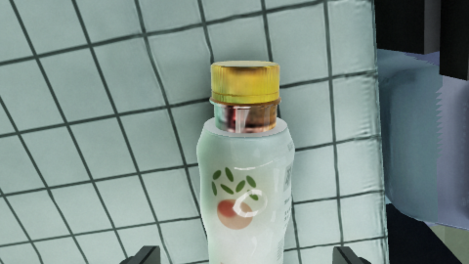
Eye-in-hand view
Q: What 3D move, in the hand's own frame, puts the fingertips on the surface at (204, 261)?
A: 1.5 inches to the left, then 1.9 inches down, then 4.0 inches forward
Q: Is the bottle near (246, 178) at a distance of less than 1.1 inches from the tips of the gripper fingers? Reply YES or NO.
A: NO
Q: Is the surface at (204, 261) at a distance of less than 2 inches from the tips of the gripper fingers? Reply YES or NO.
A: NO
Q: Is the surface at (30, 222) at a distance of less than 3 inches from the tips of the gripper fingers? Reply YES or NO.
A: NO
